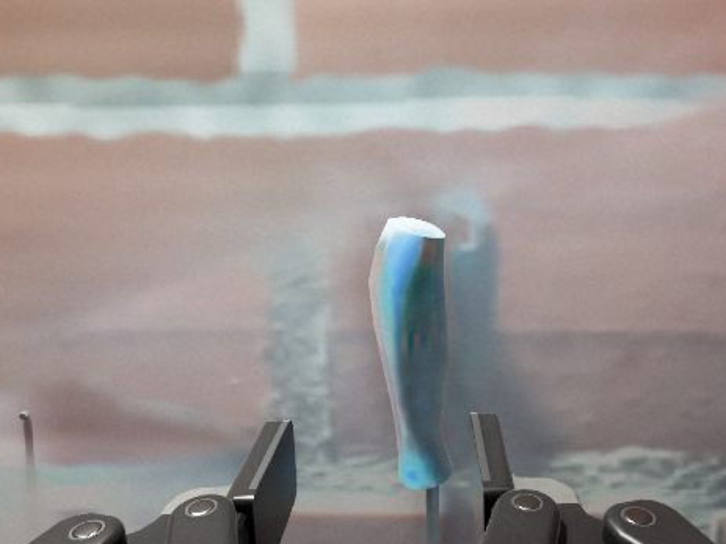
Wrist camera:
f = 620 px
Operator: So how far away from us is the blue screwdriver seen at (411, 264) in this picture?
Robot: 7.7 inches.
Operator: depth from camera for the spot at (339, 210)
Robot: 8.9 inches.
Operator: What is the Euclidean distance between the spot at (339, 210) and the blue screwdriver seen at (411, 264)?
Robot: 1.7 inches.
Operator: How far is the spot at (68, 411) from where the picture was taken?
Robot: 10.3 inches.
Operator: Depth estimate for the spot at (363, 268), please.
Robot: 9.1 inches.
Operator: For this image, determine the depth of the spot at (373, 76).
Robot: 8.3 inches.
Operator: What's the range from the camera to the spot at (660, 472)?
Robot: 9.4 inches.
